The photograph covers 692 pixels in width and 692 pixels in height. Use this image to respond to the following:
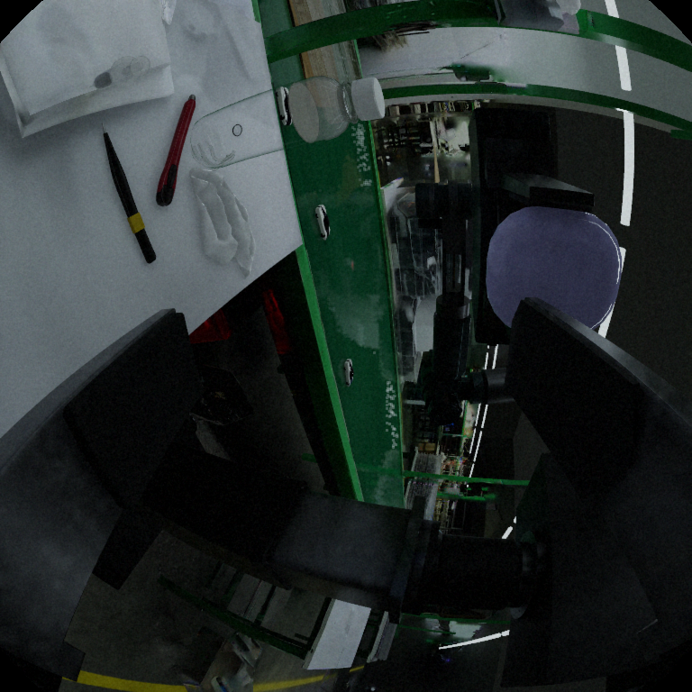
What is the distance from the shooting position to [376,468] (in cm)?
123.5

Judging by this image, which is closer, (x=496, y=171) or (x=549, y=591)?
(x=496, y=171)

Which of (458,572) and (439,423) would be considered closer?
(458,572)

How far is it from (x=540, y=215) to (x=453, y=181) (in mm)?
287

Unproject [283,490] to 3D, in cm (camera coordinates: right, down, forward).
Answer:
(-8.6, 19.9, 40.1)

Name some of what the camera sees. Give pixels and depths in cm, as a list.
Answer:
- syringe (127, 72): 8.6 cm
- white cloth (219, 233): 29.8 cm
- clear plastic bottle (322, 99): 19.7 cm

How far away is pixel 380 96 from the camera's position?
0.208 m

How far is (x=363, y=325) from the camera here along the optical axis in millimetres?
947

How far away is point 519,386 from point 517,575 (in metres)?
0.376

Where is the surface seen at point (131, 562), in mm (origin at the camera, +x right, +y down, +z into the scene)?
(-595, 600, 588)

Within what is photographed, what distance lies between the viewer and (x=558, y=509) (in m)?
0.291

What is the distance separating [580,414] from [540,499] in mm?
417

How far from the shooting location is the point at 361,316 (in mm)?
925

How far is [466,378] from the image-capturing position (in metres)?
0.545

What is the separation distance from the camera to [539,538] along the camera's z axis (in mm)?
287

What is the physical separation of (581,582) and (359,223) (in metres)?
0.915

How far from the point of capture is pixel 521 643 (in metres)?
0.218

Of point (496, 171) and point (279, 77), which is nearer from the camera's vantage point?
point (496, 171)
